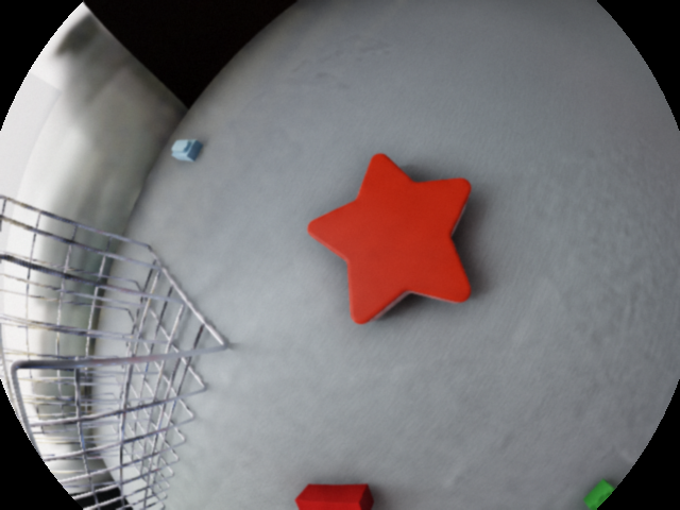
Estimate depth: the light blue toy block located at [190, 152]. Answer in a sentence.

From the lens, the light blue toy block located at [190, 152] is about 15.3 cm away.

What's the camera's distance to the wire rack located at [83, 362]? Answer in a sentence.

The z-distance from the camera to the wire rack located at [83, 362] is 4.1 cm.

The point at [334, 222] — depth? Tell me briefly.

The depth at the point at [334, 222] is 8.8 cm.

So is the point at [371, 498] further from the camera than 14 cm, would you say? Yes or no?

No

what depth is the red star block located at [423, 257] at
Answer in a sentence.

In camera coordinates, the red star block located at [423, 257] has a depth of 7.5 cm.

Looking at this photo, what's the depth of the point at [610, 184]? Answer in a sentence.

The estimated depth of the point at [610, 184] from the camera is 6.5 cm.

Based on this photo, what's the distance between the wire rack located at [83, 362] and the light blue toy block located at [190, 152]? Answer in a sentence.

The distance from the wire rack located at [83, 362] to the light blue toy block located at [190, 152] is 16.0 cm.

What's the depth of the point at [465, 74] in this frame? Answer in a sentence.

The camera sees the point at [465, 74] at a depth of 10.1 cm.

